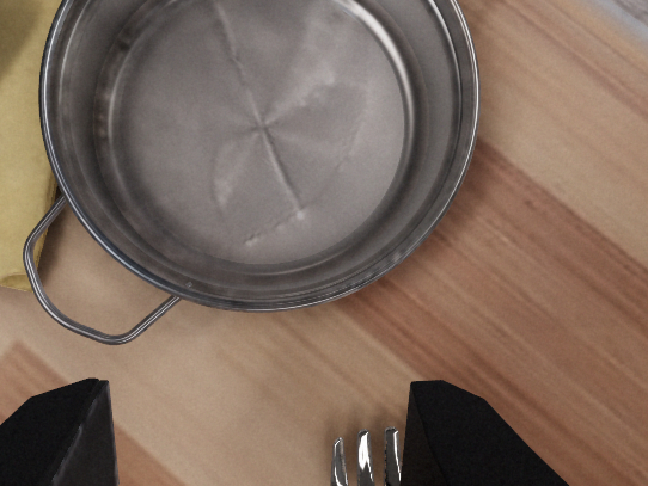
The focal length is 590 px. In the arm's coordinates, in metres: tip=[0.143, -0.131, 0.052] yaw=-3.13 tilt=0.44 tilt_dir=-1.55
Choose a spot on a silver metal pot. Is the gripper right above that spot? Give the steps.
Silver metal pot: pixel (179, 110)
Where the gripper would land: (259, 380)
Gap right in the picture ≈ -0.022 m
Gap up in the picture ≈ 0.071 m
Picture right, in the arm's axes = (cos(yaw), sin(yaw)) = (cos(-3.13), sin(-3.13)) = (-1.000, -0.012)
Picture up, in the arm's axes = (-sin(yaw), cos(yaw)) = (0.012, -1.000)
Move = gap right × picture right + gap up × picture up = -0.022 × (-1.000, -0.012) + 0.071 × (0.012, -1.000) = (0.023, -0.071) m
Target = tip + move = (0.143, -0.131) + (0.023, -0.071) = (0.166, -0.202) m
Length of the move = √(0.023² + (-0.071)²) = 0.075 m
Lined up (within 0.02 m)? 0.075 ≥ 0.02, so no
